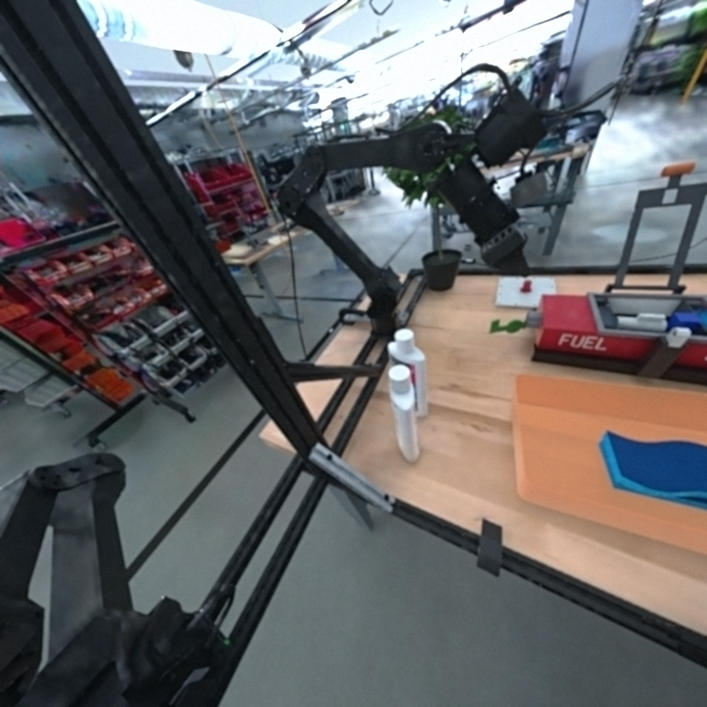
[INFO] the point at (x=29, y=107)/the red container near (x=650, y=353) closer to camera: point at (x=29, y=107)
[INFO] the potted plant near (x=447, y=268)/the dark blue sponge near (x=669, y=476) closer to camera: dark blue sponge
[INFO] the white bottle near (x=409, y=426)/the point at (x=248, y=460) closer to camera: white bottle near (x=409, y=426)
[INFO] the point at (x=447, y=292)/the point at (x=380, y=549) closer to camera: point at (x=447, y=292)
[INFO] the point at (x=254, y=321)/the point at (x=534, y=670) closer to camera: point at (x=254, y=321)
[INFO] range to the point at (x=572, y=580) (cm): 25.7
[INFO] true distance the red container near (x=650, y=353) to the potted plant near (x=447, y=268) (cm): 44.2
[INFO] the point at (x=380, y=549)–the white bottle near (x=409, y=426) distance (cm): 96.3
